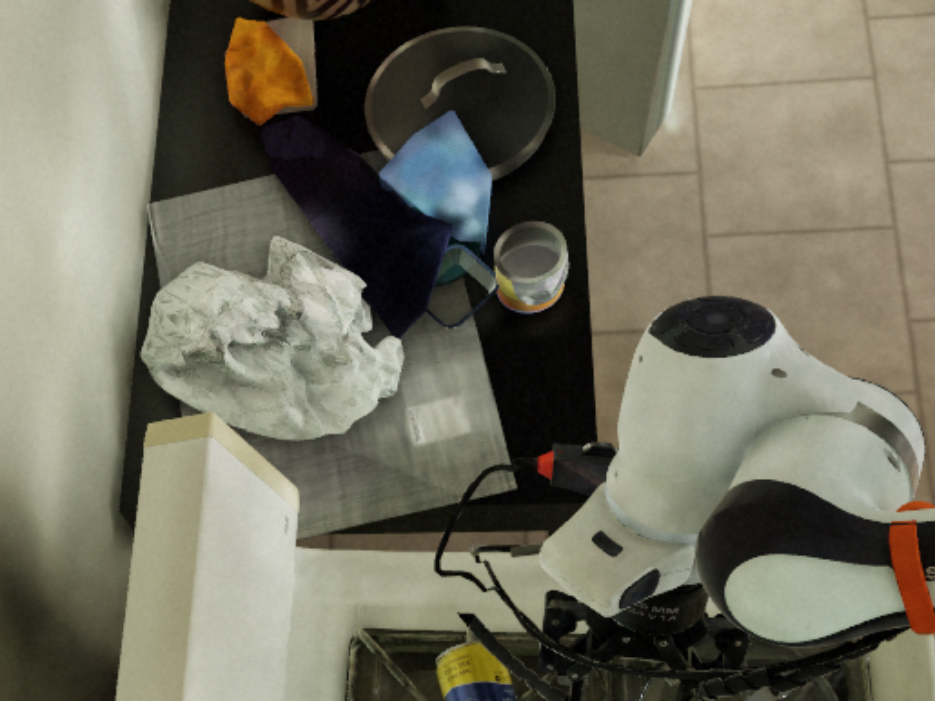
depth at the open cylindrical container (feet) ... 5.2
the crumpled white cloth at pixel (278, 325) - width (feet) ... 0.7
sensor-to-crumpled white cloth at pixel (278, 325) distance (feet) ... 5.0
